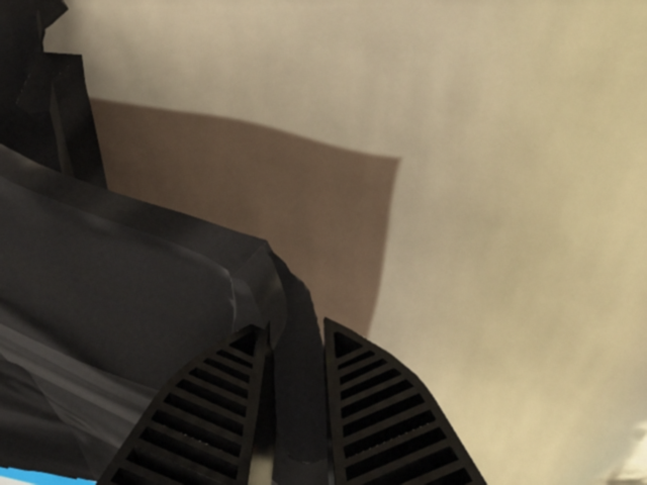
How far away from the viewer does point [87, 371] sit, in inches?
6.1 inches

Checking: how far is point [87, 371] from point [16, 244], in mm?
33 millimeters

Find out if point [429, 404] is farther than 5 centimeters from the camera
yes

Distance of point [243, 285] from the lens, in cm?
11.7 centimeters

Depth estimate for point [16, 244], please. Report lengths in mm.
137 millimeters

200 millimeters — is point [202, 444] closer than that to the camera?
yes

